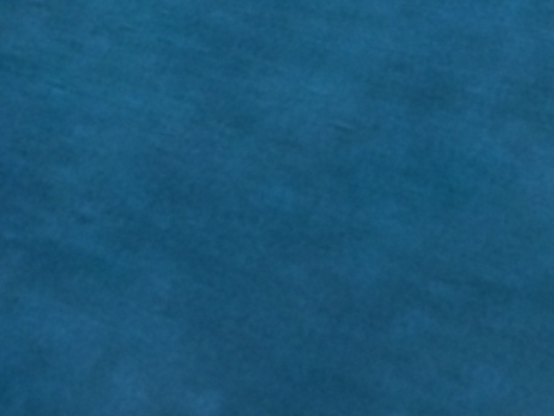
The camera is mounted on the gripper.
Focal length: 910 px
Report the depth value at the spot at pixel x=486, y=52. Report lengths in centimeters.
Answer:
About 24.9 centimeters
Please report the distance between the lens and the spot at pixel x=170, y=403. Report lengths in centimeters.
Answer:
About 18.1 centimeters
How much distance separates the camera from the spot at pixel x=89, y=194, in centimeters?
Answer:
About 21.5 centimeters
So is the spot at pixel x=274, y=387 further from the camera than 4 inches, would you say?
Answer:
Yes
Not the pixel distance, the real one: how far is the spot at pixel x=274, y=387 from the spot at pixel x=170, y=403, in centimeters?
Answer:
About 2.2 centimeters
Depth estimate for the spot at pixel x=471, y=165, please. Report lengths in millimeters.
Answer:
About 224 millimeters
